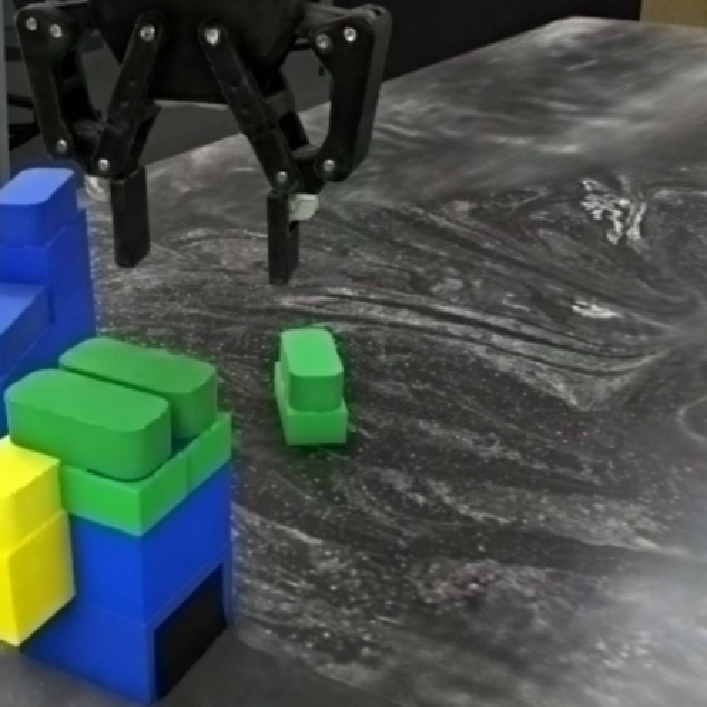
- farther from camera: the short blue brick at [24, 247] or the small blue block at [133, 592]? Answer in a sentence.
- The short blue brick is further.
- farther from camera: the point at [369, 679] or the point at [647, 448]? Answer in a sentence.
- The point at [647, 448] is further.
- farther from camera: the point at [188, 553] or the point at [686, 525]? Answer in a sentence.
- The point at [686, 525] is further.
